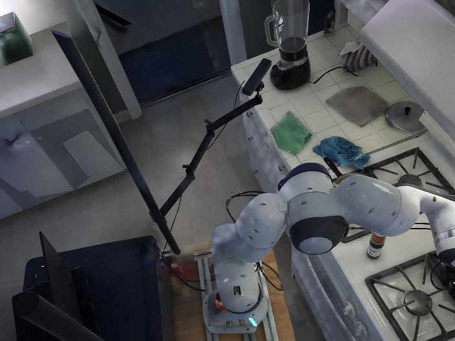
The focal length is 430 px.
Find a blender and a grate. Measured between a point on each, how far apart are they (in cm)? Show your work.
Blender: at (283, 80), depth ≈ 190.4 cm
Grate: at (426, 162), depth ≈ 162.1 cm
Gap in the image plane ≈ 63.2 cm
Depth gap = 190.4 - 162.1 = 28.3 cm
Straight-line distance = √(gap in the image plane² + depth gap²) = √(63.2² + 28.3²) = 69.2 cm
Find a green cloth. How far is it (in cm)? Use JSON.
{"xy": [296, 139], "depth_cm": 177.6}
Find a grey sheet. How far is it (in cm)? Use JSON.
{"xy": [359, 103], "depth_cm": 181.9}
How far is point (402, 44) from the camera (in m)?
1.040
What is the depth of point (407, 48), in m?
1.029
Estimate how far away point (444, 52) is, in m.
0.975
